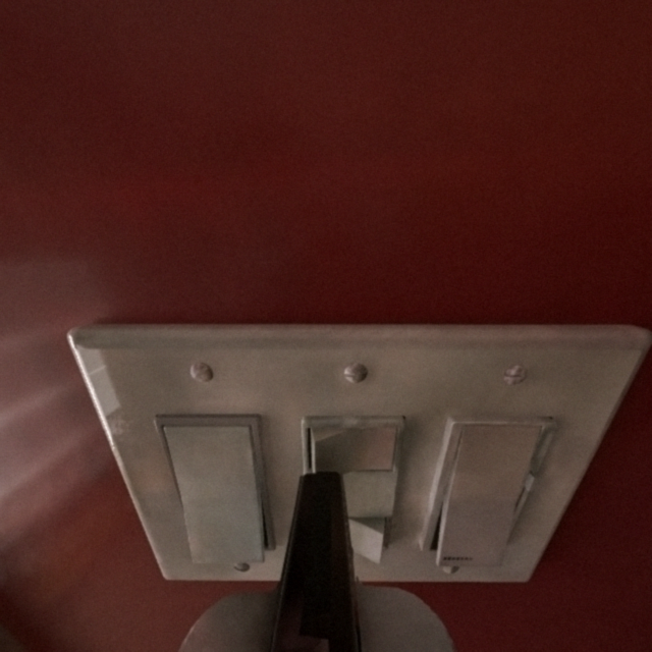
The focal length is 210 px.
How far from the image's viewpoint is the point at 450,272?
6.0 cm

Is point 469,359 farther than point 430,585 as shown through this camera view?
No

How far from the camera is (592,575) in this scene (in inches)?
4.14

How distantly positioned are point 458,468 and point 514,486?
22mm

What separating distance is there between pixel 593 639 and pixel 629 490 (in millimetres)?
127

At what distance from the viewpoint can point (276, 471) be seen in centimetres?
7.5

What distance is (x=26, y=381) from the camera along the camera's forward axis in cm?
7.3

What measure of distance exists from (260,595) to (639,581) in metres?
0.20

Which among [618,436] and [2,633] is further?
[2,633]

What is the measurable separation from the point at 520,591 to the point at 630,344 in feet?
0.46

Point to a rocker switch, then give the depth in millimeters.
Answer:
(491,493), 73 millimeters

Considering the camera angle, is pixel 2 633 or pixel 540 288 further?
pixel 2 633

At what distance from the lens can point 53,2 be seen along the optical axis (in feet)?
0.14

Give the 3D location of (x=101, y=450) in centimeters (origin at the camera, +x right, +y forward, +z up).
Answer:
(-8.7, 8.2, -4.8)

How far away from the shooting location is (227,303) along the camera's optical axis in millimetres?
64

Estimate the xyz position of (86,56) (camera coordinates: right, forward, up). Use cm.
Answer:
(-5.2, 4.7, 5.9)

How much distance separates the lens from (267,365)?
0.06 m

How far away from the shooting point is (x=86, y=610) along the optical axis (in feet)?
0.39
